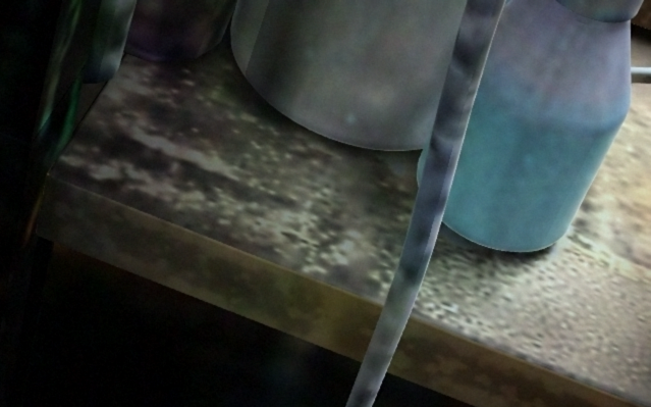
more distant of point (x=329, y=46) / point (x=379, y=344) ... point (x=329, y=46)
distance camera to point (x=567, y=129) (centimetres) ... 35.5
camera depth of point (x=465, y=384) (centimetres) ... 36.6
